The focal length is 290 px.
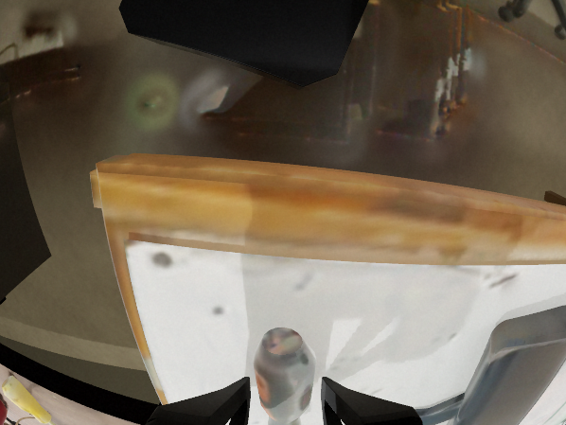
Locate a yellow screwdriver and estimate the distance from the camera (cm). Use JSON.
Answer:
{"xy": [23, 399], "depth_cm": 17.7}

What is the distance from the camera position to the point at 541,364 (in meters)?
0.12

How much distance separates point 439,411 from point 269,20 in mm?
740

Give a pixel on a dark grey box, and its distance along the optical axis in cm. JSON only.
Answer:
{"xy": [520, 341], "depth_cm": 11.2}

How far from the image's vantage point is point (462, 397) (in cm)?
15.0

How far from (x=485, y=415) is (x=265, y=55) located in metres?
0.72

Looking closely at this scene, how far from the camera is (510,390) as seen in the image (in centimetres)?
12.6

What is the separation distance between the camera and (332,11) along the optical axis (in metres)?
0.56

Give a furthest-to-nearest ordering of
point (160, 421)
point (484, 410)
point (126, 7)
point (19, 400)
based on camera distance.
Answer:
point (126, 7), point (19, 400), point (484, 410), point (160, 421)

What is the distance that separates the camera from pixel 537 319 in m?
0.12

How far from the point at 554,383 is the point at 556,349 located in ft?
0.39

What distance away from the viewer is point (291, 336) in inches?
4.51

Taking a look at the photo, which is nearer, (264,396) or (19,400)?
(264,396)

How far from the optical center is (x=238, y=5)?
55.9cm

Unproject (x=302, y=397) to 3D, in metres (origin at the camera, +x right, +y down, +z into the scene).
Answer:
(0.009, 0.084, 0.113)

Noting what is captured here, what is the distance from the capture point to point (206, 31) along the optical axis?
1.916 ft

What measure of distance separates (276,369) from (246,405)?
42 mm

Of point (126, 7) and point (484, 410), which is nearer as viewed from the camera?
point (484, 410)

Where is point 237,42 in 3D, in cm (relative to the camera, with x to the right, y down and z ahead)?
(-10.9, -39.9, 59.5)
